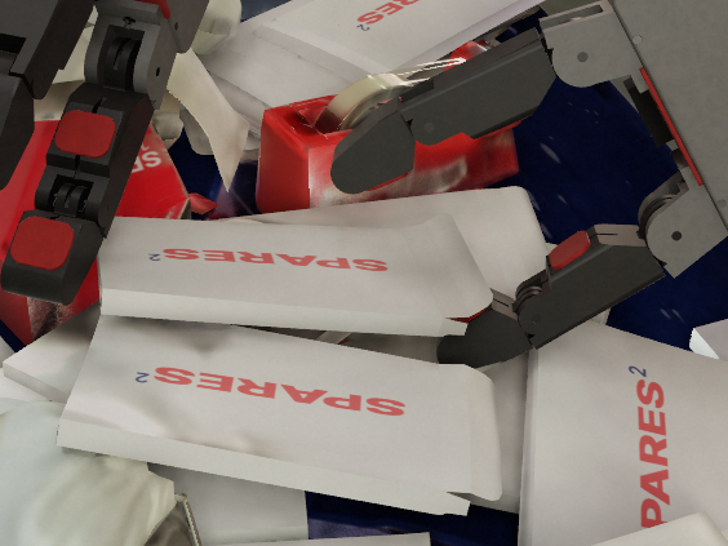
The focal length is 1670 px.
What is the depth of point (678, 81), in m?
0.94
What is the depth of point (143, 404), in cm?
87.8
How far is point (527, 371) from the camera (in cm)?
104.9
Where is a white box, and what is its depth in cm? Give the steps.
Position in the image: (386, 439)
Edges: (78, 375), (499, 447)
Apparent span = √((499 - 78)² + (447 - 375)²) = 427 px
Physical span ≈ 22.9 cm
Distance = focal length × physical span / apparent span = 1670 × 22.9 / 427 = 89.6 cm
